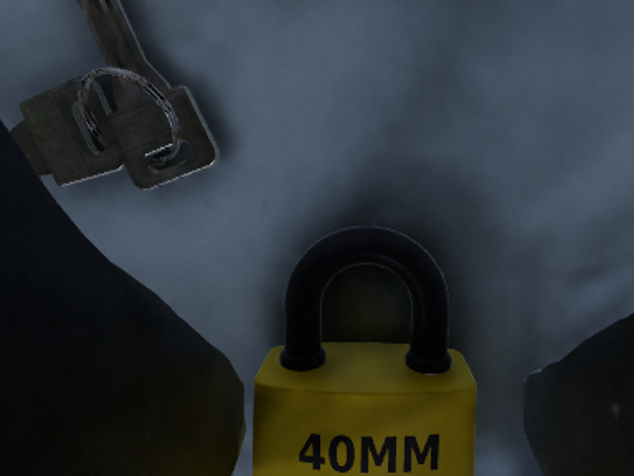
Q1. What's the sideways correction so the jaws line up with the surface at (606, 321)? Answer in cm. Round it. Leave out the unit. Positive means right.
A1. +5

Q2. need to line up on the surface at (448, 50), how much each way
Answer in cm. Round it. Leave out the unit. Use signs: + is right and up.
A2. (+1, +7)

